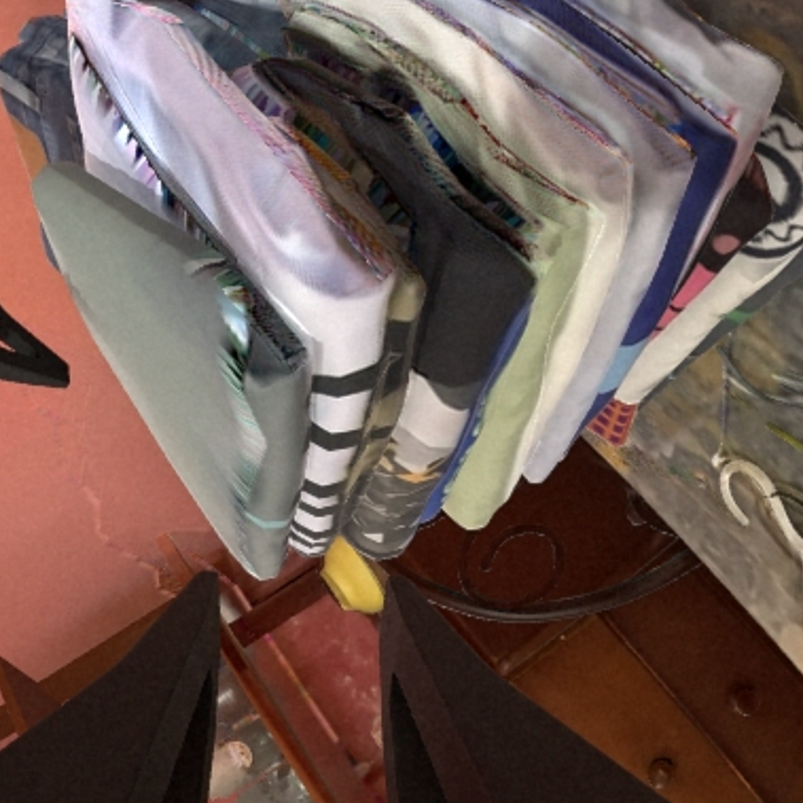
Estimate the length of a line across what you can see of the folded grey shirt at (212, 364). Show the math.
True span ~ 13.2 cm
Edge pixels: (97, 177), (298, 503)
Span in pixels = sqrt((298 - 97)**2 + (503 - 177)**2) = 383 px
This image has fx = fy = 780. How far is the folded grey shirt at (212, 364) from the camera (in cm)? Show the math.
Depth = focal length * true span / span in pixels = 780 * 13.2 / 383 = 26.9 cm
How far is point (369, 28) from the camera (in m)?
0.240
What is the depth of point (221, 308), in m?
0.204
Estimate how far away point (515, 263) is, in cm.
20.6
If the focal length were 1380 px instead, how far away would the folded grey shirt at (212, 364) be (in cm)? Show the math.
Depth = focal length * true span / span in pixels = 1380 * 13.2 / 383 = 47.6 cm
